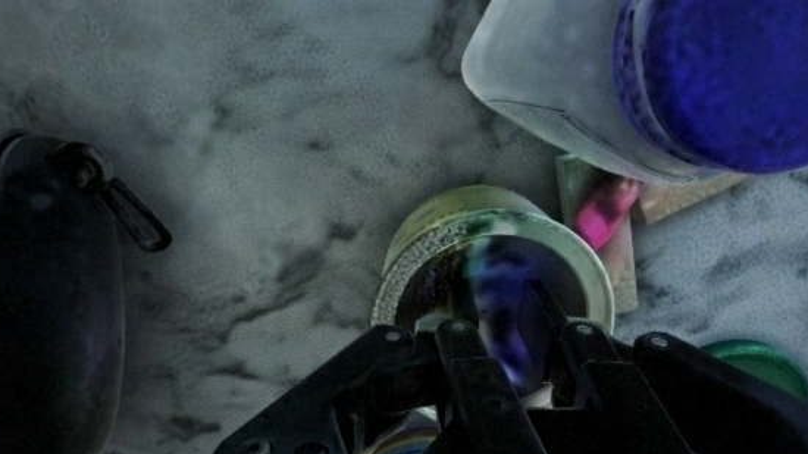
To center the spot at pixel column 181, row 179 on the tool axis, the gripper moves 5.3 inches left and 1.5 inches up.
To center the spot at pixel column 268, row 71 on the tool axis, the gripper moves 3.5 inches left and 3.3 inches up.
To center the spot at pixel column 202, row 426 on the tool axis, the gripper moves 5.8 inches left and 3.8 inches down.
Along the tool axis, the spot at pixel column 181, row 179 sits beyond the tool tip by 1.9 inches.
